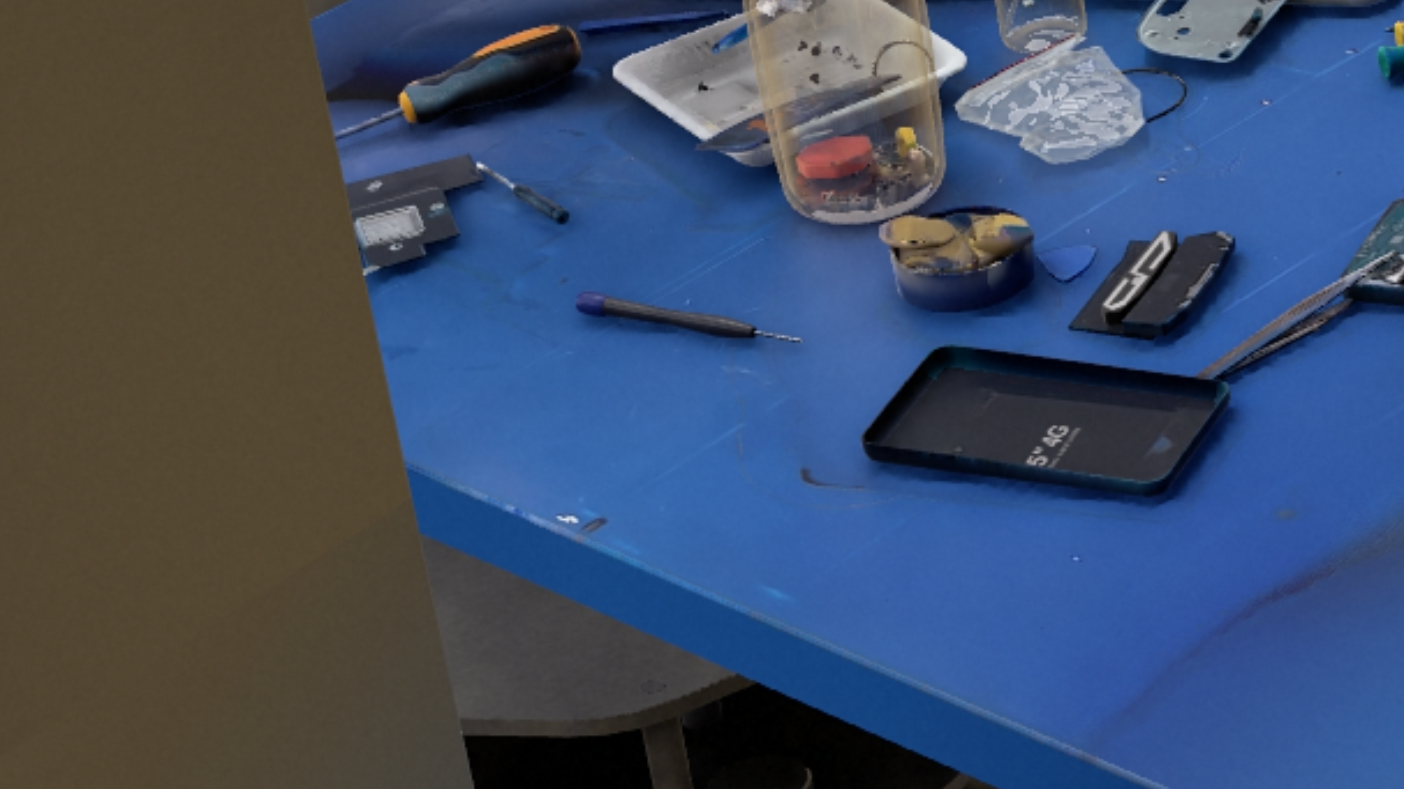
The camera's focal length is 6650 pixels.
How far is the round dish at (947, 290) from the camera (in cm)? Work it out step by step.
Actual size ≈ 6.0 cm
Edges: (895, 279), (1033, 277)
Size in the image = sqrt((1033 - 895)^2 + (279 - 277)^2) = 138 px
Distance from the camera = focal length * actual size / size in the image = 6650 * 6.0 / 138 = 289.1 cm
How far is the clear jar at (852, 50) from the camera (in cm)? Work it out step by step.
Actual size ≈ 7.9 cm
Edges: (754, 67), (931, 37)
Size in the image = sqrt((931 - 754)^2 + (67 - 37)^2) = 180 px
Distance from the camera = focal length * actual size / size in the image = 6650 * 7.9 / 180 = 291.9 cm
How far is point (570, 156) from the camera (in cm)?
306.2
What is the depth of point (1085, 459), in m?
2.741
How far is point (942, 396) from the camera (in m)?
2.805
